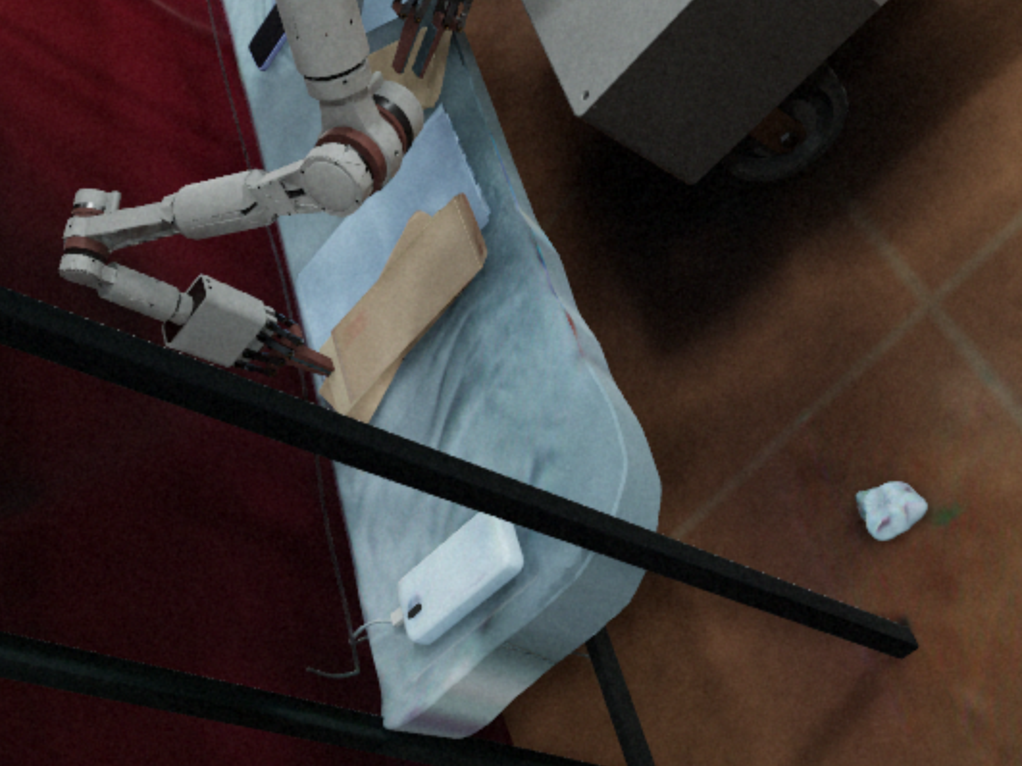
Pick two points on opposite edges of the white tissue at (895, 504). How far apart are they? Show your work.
Actual size ≈ 6.4 cm
Edge pixels: (864, 520), (917, 494)
Size in pixels = sqrt((917 - 864)^2 + (520 - 494)^2) = 59 px
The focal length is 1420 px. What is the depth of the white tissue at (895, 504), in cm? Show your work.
Depth = focal length * actual size / size in pixels = 1420 * 6.4 / 59 = 154.0 cm
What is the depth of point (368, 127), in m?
1.267
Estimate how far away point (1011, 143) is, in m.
1.588
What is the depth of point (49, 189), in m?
2.188
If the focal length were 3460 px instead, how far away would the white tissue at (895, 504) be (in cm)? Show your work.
Depth = focal length * actual size / size in pixels = 3460 * 6.4 / 59 = 375.3 cm
